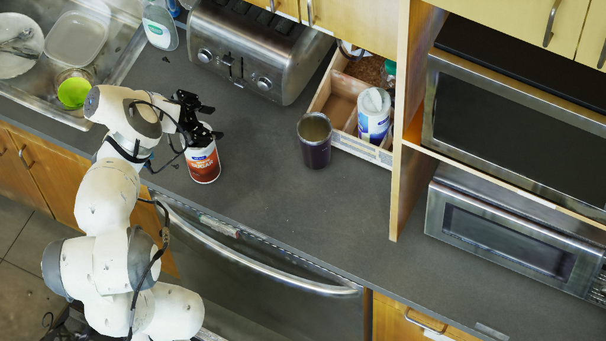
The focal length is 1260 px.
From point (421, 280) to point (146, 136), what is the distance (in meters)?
0.754

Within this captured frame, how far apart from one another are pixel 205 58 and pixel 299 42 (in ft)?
0.834

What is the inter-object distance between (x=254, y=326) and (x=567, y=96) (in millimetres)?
1875

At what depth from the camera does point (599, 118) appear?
2.092 m

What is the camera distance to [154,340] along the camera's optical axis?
265.1 centimetres

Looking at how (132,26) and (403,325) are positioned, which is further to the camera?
(132,26)

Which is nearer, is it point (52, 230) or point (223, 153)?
point (223, 153)

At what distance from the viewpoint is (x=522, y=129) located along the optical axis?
2.228m

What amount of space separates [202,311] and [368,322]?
771mm

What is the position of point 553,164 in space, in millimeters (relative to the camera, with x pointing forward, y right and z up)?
(2284, 452, 10)

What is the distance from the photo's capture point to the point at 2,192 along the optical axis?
3867 mm

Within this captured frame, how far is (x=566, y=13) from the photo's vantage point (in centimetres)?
188.4

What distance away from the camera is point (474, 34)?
2166 mm

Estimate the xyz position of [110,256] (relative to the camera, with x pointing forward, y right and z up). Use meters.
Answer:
(2.270, -0.346, -0.155)

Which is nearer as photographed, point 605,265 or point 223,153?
point 605,265

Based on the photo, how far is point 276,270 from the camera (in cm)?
302.7

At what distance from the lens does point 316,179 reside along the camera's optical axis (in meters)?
3.043
